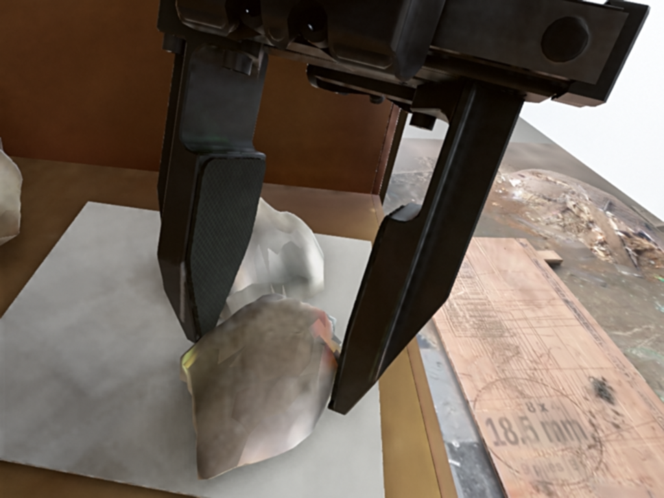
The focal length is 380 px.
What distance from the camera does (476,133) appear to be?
65 millimetres

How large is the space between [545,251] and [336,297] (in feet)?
5.76

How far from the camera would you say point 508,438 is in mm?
957

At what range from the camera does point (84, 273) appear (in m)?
0.15

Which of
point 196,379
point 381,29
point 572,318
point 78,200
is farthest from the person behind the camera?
point 572,318

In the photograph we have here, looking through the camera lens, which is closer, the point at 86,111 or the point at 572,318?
the point at 86,111

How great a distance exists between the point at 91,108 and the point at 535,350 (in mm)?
1318

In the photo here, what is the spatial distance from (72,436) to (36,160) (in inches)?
7.19

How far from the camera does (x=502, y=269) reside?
1.49 m

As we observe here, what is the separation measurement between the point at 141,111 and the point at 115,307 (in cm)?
11.8

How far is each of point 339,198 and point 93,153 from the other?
146mm

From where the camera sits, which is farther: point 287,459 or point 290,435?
point 287,459

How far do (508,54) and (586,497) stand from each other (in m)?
1.17

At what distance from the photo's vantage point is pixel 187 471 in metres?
0.10

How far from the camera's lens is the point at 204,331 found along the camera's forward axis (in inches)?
4.00

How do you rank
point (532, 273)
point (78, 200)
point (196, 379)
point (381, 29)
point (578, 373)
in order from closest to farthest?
point (381, 29) → point (196, 379) → point (78, 200) → point (578, 373) → point (532, 273)

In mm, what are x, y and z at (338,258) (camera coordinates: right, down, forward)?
(3, 5, 183)

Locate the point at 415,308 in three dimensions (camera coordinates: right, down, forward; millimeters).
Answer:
(17, 12, 75)

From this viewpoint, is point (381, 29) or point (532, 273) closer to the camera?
point (381, 29)

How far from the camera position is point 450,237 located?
70 millimetres

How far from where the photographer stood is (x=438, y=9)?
0.05m

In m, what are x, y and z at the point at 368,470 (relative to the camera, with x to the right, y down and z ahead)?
(0.011, 0.064, 0.110)

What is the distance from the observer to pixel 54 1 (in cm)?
17.3
